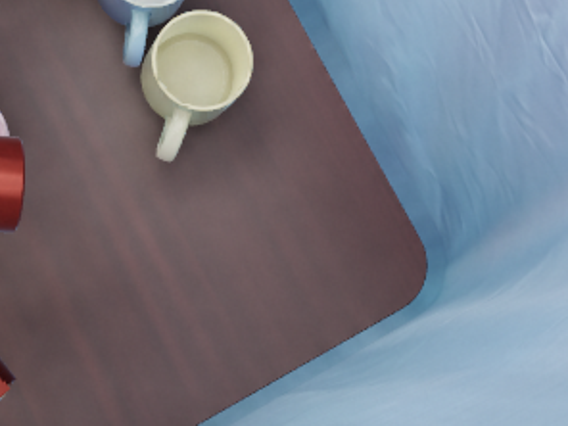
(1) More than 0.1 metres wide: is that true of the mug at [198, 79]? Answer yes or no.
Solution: No
